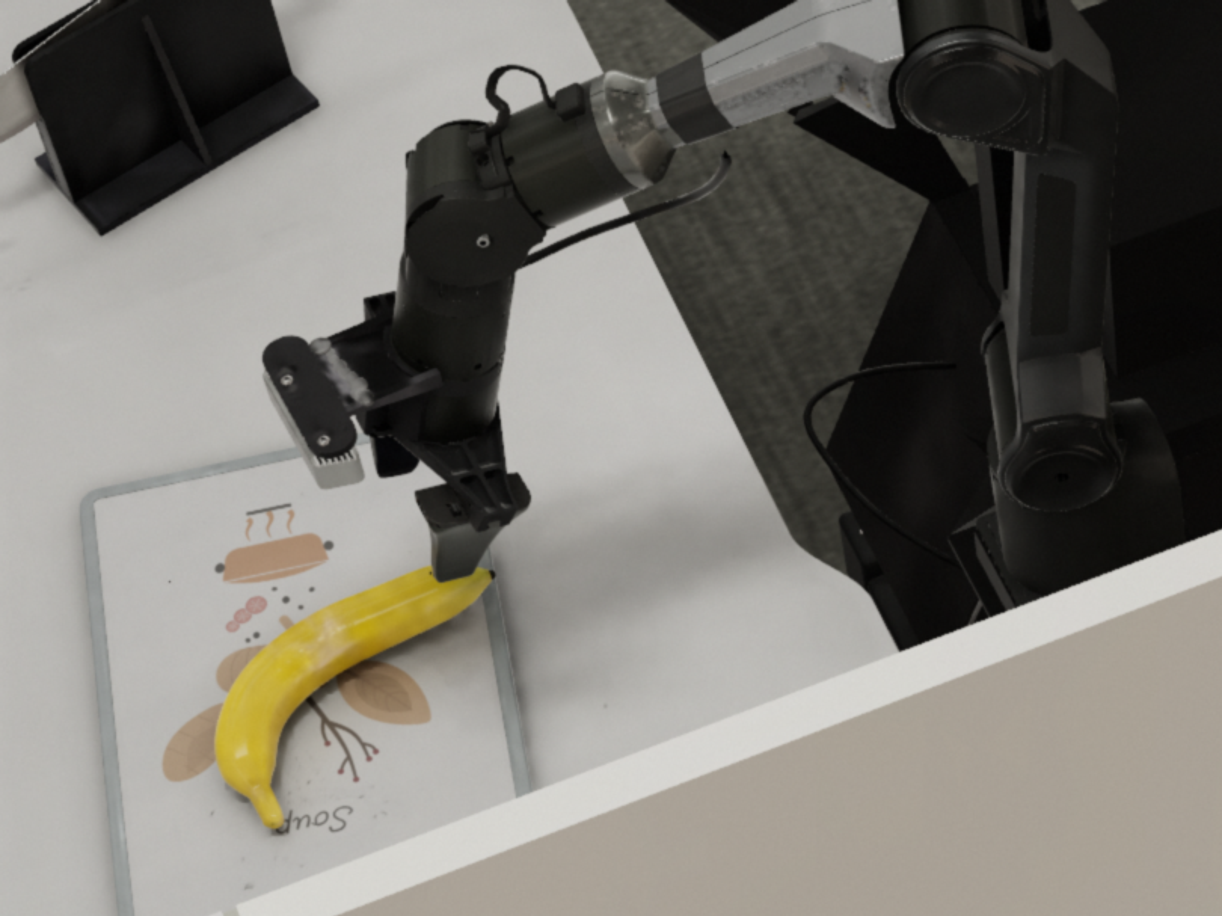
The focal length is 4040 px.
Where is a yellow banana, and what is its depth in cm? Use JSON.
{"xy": [313, 666], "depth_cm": 216.5}
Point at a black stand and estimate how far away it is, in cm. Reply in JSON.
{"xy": [198, 67], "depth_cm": 243.5}
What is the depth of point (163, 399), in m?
2.345
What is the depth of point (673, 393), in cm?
230.6
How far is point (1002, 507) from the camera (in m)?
2.105
